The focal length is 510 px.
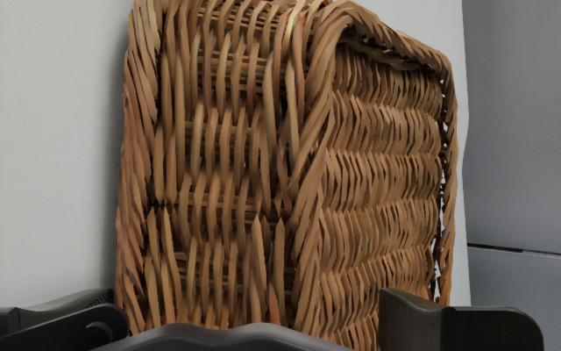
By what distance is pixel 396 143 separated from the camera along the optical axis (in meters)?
0.238

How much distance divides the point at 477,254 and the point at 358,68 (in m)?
0.433

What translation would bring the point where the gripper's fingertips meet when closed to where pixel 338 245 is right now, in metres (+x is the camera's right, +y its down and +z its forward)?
(0.035, -0.027, 0.005)

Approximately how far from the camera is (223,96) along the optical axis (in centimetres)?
17.8

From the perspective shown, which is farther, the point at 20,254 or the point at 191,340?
the point at 20,254

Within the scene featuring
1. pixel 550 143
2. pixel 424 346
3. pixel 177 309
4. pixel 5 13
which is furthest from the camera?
pixel 550 143

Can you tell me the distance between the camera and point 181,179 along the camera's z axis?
18.4 centimetres

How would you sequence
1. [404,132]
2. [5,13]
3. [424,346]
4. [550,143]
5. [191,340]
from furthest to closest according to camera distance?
[550,143] > [404,132] > [5,13] > [424,346] > [191,340]

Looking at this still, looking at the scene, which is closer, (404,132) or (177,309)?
(177,309)

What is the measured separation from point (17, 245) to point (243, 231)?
75 millimetres

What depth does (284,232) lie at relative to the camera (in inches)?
6.67

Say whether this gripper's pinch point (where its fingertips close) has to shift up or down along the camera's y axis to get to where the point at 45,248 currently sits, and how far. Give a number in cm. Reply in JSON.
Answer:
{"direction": "up", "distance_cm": 2.9}

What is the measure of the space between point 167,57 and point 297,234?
7.7 centimetres

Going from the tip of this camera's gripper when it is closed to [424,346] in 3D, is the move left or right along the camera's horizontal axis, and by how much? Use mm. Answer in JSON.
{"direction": "right", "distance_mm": 52}

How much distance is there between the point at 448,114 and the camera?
11.06 inches

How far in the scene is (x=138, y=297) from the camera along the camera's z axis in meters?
0.183

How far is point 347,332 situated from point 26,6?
170 mm

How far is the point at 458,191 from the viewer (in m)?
0.492

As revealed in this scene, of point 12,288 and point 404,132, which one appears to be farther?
point 404,132

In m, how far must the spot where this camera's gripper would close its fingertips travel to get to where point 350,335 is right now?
0.049

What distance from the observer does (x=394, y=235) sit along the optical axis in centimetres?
24.3

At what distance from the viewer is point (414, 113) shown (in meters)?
0.254

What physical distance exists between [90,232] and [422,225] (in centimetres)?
16.5

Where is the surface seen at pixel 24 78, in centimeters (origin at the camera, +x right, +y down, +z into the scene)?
(-8.4, -3.2, 16.8)

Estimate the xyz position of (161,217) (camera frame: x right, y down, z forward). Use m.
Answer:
(-0.042, 0.015, 0.181)

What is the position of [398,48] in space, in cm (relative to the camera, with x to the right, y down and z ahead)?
(5.1, -5.4, 21.9)

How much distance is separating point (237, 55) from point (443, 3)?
0.325 metres
